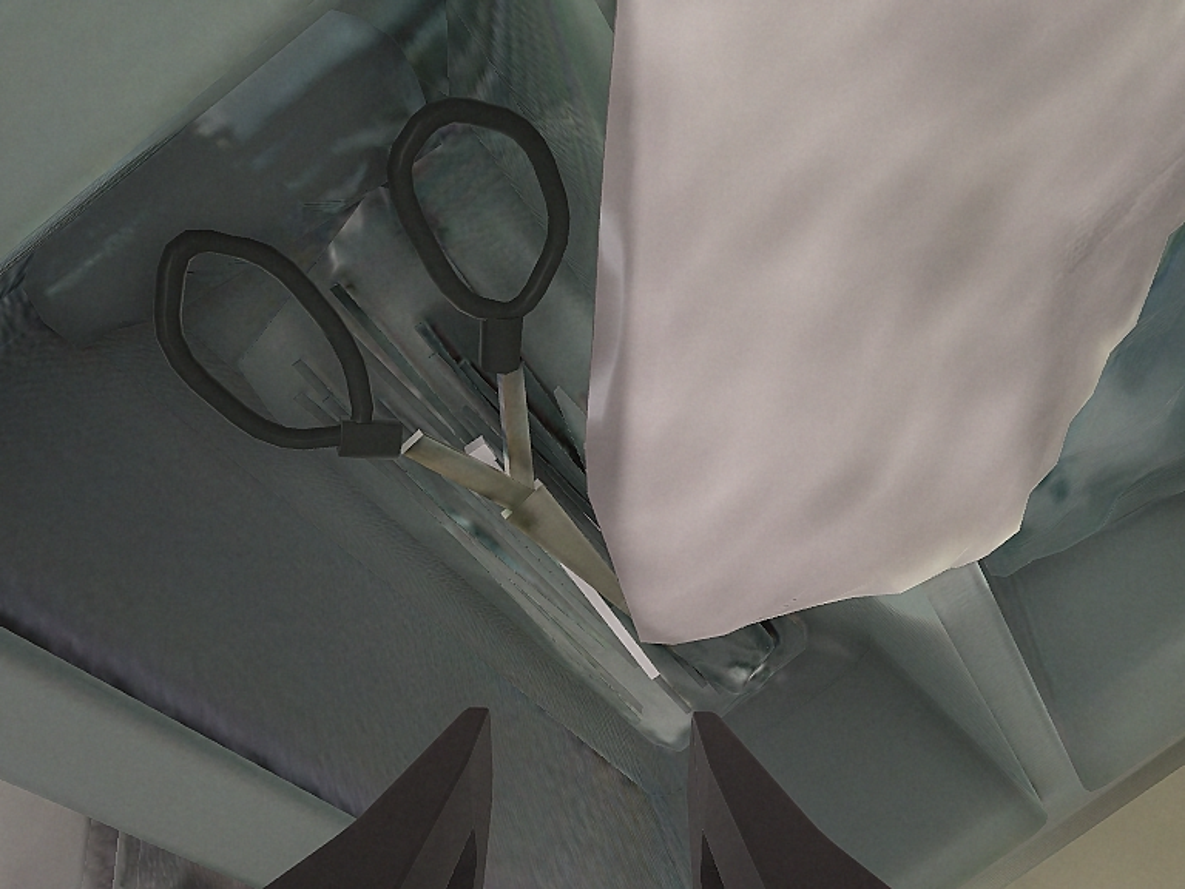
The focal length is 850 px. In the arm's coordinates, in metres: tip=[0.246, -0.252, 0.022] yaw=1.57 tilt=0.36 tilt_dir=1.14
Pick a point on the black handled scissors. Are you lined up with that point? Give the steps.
Black handled scissors: at (513, 494)
Where the gripper would land: (449, 388)
Gap right in the picture ≈ 0.010 m
Gap up in the picture ≈ -0.021 m
Picture right, in the arm's axes = (cos(yaw), sin(yaw)) = (cos(1.57), sin(1.57)) = (0.001, 1.000)
Picture up, in the arm's axes = (-sin(yaw), cos(yaw)) = (-1.000, 0.001)
Move = gap right × picture right + gap up × picture up = 0.010 × (0.001, 1.000) + (-0.021) × (-1.000, 0.001) = (0.021, 0.010) m
Target = tip + move = (0.246, -0.252) + (0.021, 0.010) = (0.267, -0.242) m
Length of the move = √(0.021² + 0.010²) = 0.023 m
Lined up (within 0.02 m)? 0.023 ≥ 0.02, so no
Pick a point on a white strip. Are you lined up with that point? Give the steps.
White strip: at (594, 594)
Where the gripper would land: (449, 388)
Gap right in the picture ≈ 0.033 m
Gap up in the picture ≈ -0.062 m
Picture right, in the arm's axes = (cos(yaw), sin(yaw)) = (cos(1.57), sin(1.57)) = (0.001, 1.000)
Picture up, in the arm's axes = (-sin(yaw), cos(yaw)) = (-1.000, 0.001)
Move = gap right × picture right + gap up × picture up = 0.033 × (0.001, 1.000) + (-0.062) × (-1.000, 0.001) = (0.062, 0.033) m
Target = tip + move = (0.246, -0.252) + (0.062, 0.033) = (0.308, -0.219) m
Length of the move = √(0.062² + 0.033²) = 0.070 m
Lined up (within 0.02 m)? 0.070 ≥ 0.02, so no
